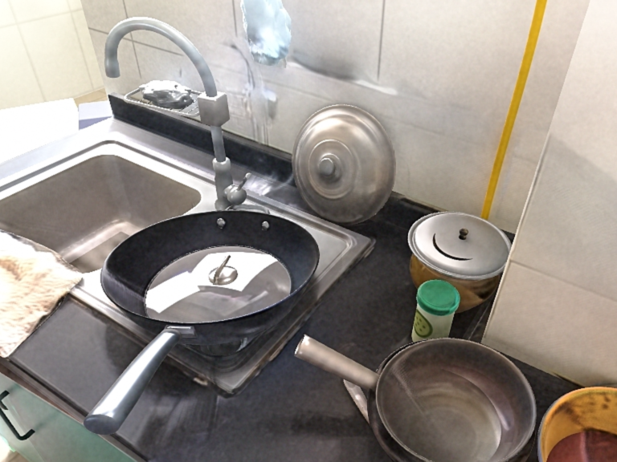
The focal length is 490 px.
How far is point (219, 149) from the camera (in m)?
0.923
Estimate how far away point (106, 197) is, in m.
1.221
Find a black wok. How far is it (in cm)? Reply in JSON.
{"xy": [124, 278], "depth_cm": 80.3}
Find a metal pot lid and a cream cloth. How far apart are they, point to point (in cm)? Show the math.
Metal pot lid: at (340, 154), depth ≈ 91.3 cm
Cream cloth: at (23, 272), depth ≈ 83.3 cm
Difference across the image ≈ 57.4 cm
Depth difference = 91.3 - 83.3 = 8.0 cm
Total distance = √(difference across the image² + depth difference²) = √(57.4² + 8.0²) = 58.0 cm
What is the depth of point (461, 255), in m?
0.759
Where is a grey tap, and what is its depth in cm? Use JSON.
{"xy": [213, 113], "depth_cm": 86.3}
